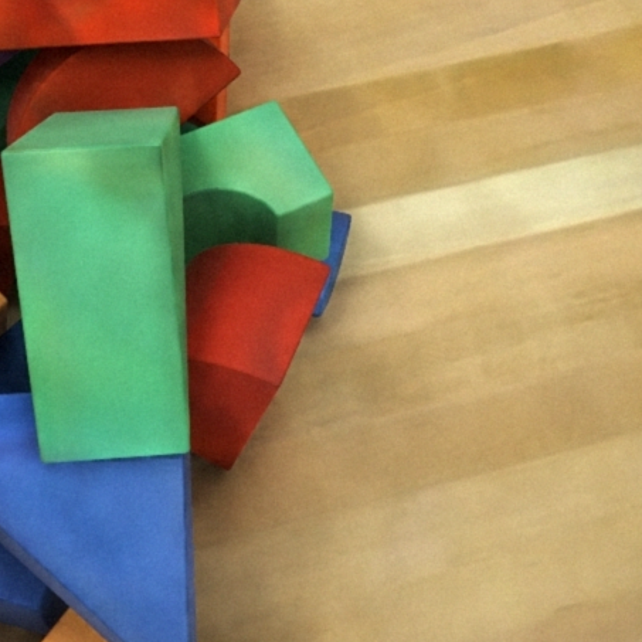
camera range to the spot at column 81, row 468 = 0.27 m
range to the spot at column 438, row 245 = 0.39 m
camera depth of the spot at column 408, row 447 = 0.36 m
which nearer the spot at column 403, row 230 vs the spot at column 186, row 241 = the spot at column 186, row 241
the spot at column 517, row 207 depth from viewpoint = 0.40 m
